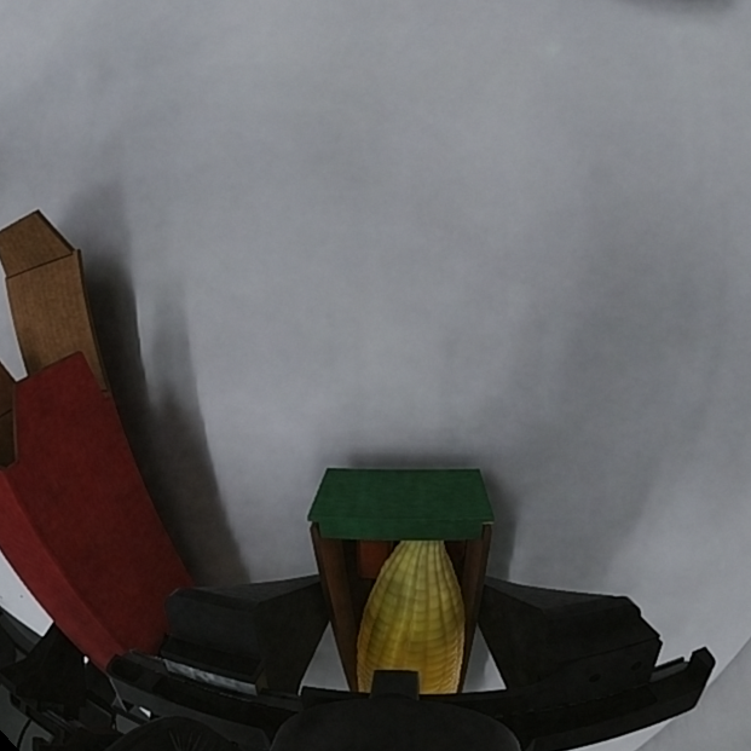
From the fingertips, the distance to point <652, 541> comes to 0.140 m.
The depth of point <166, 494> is 0.162 m.
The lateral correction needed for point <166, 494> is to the left.
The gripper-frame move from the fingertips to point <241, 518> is 0.081 m left, 0.020 m up and 0.011 m forward.
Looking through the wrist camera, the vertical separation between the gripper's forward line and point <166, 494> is 0.028 m up.
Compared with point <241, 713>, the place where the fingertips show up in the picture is higher.
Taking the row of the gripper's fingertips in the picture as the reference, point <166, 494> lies above it.
